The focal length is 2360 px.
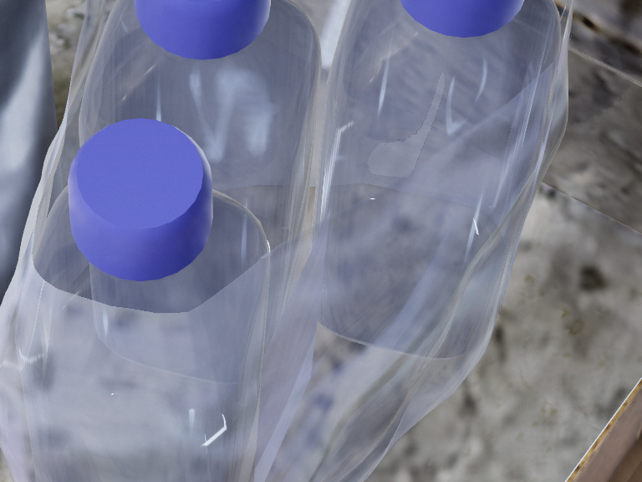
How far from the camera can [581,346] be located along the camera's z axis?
697 mm

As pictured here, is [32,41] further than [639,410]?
No

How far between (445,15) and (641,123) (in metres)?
0.14

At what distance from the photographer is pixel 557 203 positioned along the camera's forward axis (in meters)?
0.72

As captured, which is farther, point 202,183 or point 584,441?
point 584,441

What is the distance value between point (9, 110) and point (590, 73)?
16.6 centimetres

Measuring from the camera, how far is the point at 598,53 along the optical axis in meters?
0.63

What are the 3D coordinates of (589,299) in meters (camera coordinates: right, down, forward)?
(0.080, 0.018, 0.704)

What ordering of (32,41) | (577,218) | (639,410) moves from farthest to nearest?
(577,218) → (639,410) → (32,41)

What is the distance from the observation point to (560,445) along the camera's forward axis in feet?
2.24

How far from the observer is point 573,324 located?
2.295ft

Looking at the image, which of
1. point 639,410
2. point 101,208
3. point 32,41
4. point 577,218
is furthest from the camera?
point 577,218

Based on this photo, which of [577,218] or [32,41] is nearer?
[32,41]

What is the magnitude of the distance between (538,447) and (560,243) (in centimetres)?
6.7

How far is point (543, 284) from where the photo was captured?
2.313ft

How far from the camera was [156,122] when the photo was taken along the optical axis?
1.694 feet

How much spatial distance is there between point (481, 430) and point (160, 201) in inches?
7.99

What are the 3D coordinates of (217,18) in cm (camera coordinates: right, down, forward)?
(-2.3, -5.0, 53.1)

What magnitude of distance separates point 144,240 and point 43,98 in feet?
0.41

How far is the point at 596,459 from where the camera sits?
25.28 inches

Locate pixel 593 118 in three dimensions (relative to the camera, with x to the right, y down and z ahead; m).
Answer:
(0.078, -0.035, 0.677)

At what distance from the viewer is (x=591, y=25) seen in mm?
621
